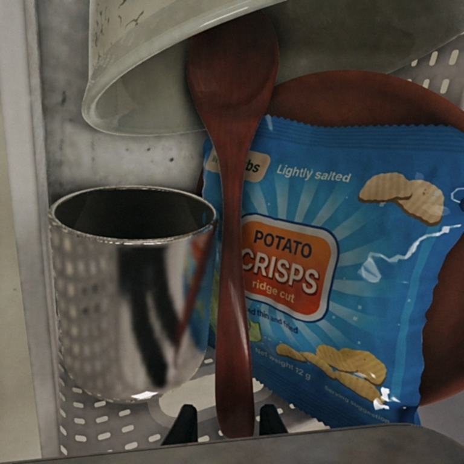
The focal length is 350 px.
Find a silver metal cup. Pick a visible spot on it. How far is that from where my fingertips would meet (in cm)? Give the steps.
Where the fingertips would meet: pixel (228, 426), depth ≈ 14.1 cm
Silver metal cup: pixel (152, 255), depth ≈ 11.9 cm
Ahead = object depth − fingertip depth = 11.9 − 14.1 = -2.2 cm
Right of the fingertips ≈ -2.5 cm
Down from the fingertips ≈ -6.9 cm
Distance = √(ahead² + right² + down²) = √((-2.2)² + (-2.5)² + (-6.9)²) = 7.7 cm
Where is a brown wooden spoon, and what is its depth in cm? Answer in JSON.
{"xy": [214, 66], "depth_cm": 15.9}
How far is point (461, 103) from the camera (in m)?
0.13
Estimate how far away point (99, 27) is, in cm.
8.6
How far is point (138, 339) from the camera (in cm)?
13.1
